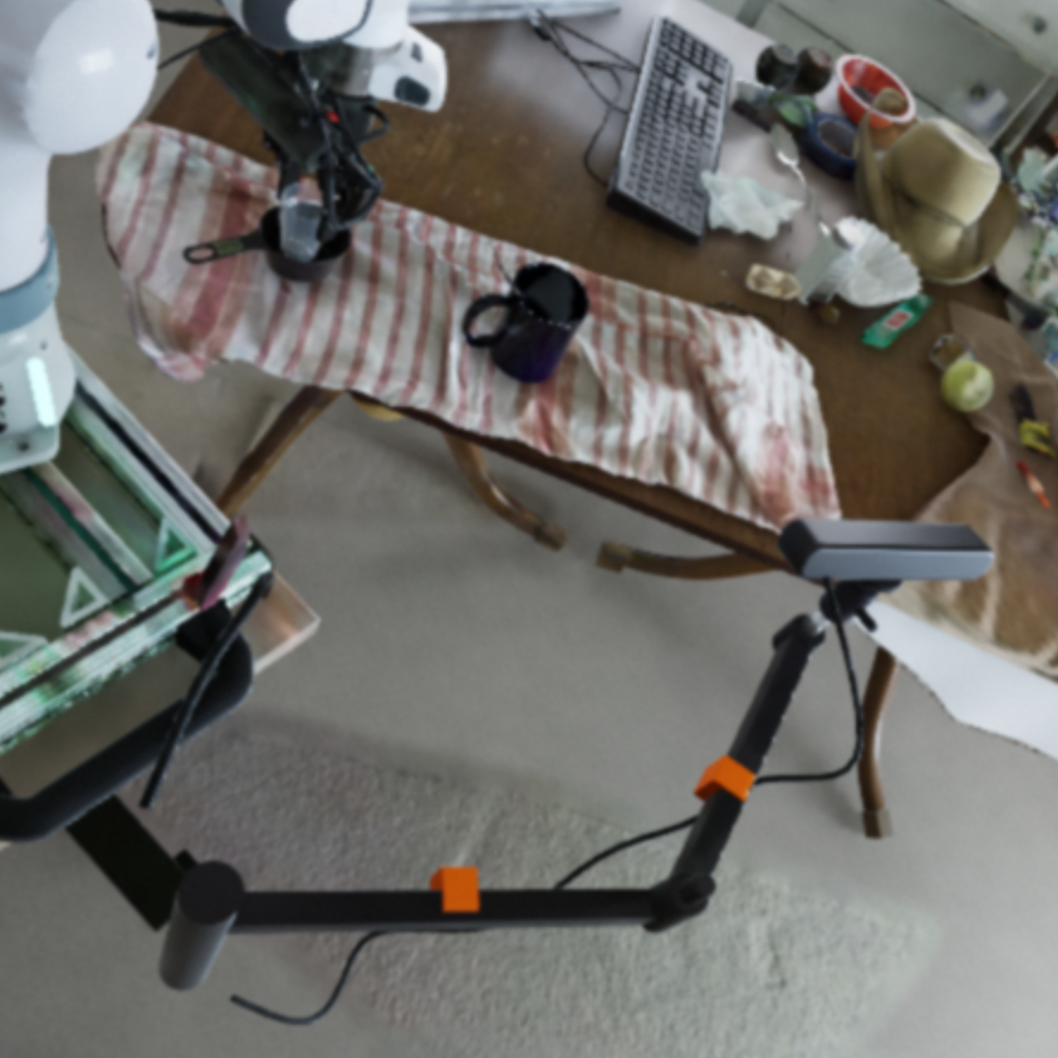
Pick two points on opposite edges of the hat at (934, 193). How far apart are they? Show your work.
Real span ≈ 28.7 cm
Edge pixels: (860, 120), (997, 256)
Span in the image = √((997 − 860)² + (256 − 120)²) = 193 px
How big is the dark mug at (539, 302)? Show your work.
Real span ≈ 12.2 cm
Edge pixels: (494, 361), (567, 268)
Span in the image = √((567 − 494)² + (361 − 268)²) = 118 px
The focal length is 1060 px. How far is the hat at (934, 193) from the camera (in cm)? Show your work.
Distance = focal length × real span / span in the image = 1060 × 28.7 / 193 = 157.6 cm
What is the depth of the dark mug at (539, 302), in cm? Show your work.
Distance = focal length × real span / span in the image = 1060 × 12.2 / 118 = 109.6 cm
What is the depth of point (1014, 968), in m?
2.02
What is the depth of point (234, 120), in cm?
116.9
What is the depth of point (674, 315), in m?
1.26
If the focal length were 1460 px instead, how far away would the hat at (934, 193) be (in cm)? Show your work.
Distance = focal length × real span / span in the image = 1460 × 28.7 / 193 = 217.1 cm
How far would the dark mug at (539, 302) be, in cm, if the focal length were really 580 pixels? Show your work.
Distance = focal length × real span / span in the image = 580 × 12.2 / 118 = 60.0 cm
